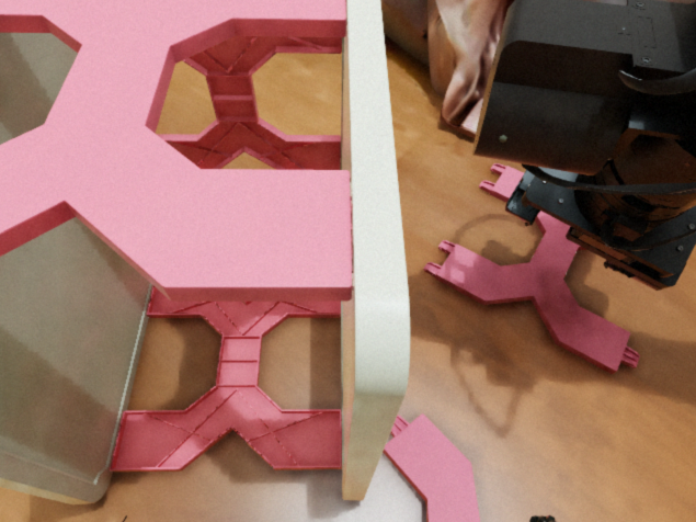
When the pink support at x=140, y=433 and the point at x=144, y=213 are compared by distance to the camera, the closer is the point at x=144, y=213.
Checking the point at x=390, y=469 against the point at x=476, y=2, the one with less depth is the point at x=390, y=469.
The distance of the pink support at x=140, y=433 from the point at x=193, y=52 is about 286 mm.
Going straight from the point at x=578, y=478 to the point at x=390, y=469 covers 136 mm.
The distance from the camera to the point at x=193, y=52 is 185 mm.
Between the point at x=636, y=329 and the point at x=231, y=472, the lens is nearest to the point at x=231, y=472.
